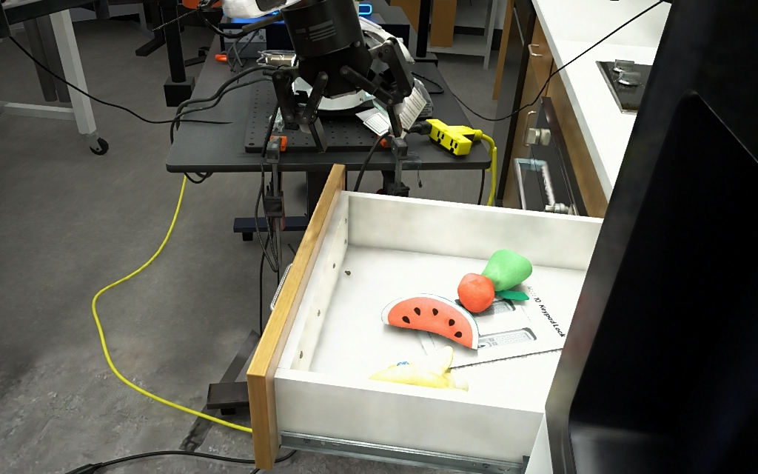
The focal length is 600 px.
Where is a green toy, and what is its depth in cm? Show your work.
Location: (511, 265)
Endpoints: (504, 297), (509, 249)
Size in pixels = √((509 - 504)² + (297 - 249)²) = 48 px
True size ≈ 7.1 cm
Depth = focal length × true size / size in pixels = 600 × 7.1 / 48 = 88.8 cm
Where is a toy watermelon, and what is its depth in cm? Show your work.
Location: (460, 324)
Endpoints: (389, 303), (478, 328)
Size in pixels = √((478 - 389)² + (328 - 303)²) = 92 px
True size ≈ 12.1 cm
Depth = focal length × true size / size in pixels = 600 × 12.1 / 92 = 78.9 cm
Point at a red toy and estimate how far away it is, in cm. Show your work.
Location: (483, 293)
Endpoints: (462, 278), (489, 305)
Size in pixels = √((489 - 462)² + (305 - 278)²) = 38 px
True size ≈ 5.1 cm
Depth = focal length × true size / size in pixels = 600 × 5.1 / 38 = 80.5 cm
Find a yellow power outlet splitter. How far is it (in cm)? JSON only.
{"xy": [445, 138], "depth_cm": 112.6}
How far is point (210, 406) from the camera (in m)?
1.503
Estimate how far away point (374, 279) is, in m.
0.910
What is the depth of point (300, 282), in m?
0.701
